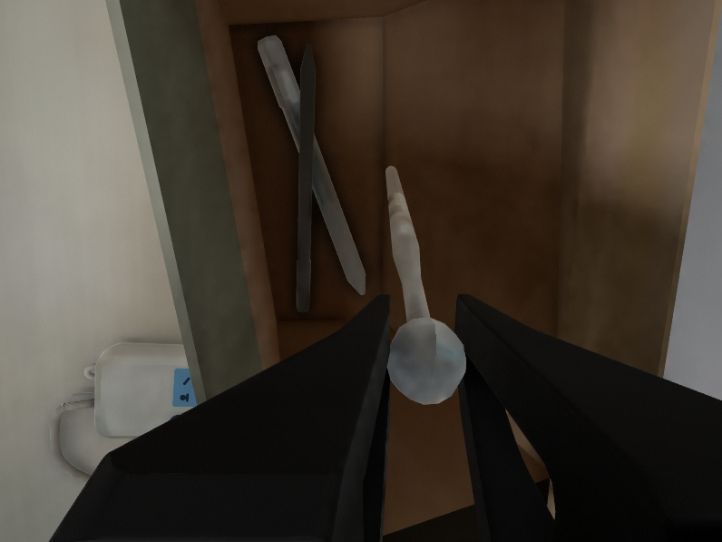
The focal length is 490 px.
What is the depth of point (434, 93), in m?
0.264
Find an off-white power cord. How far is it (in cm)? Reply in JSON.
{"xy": [73, 469], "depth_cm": 38.8}
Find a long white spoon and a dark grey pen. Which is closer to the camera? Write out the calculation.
Long white spoon: pixel (434, 352), depth ~ 9.2 cm
Dark grey pen: pixel (307, 102), depth ~ 32.6 cm
Depths: 9.2 < 32.6
Answer: long white spoon
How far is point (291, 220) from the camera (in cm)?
37.6
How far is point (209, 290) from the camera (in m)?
0.117
